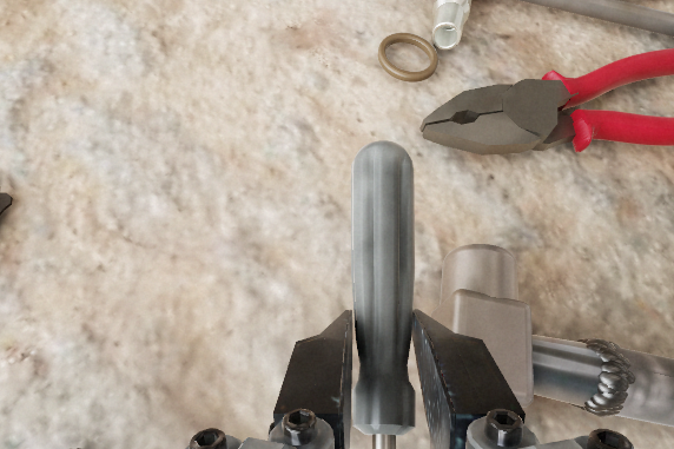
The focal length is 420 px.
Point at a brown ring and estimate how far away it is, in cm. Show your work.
Position in the image: (431, 57)
Edges: (380, 43), (434, 70)
Apparent size = √((434 - 380)² + (70 - 43)²) = 60 px
Physical size ≈ 3.3 cm
Distance = focal length · physical size / apparent size = 420 · 3.3 / 60 = 23.1 cm
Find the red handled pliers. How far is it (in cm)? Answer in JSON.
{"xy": [464, 119], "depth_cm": 21.3}
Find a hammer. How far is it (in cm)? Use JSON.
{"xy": [648, 390], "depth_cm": 14.7}
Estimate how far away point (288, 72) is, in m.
0.22
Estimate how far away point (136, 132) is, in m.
0.19
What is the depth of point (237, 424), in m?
0.15
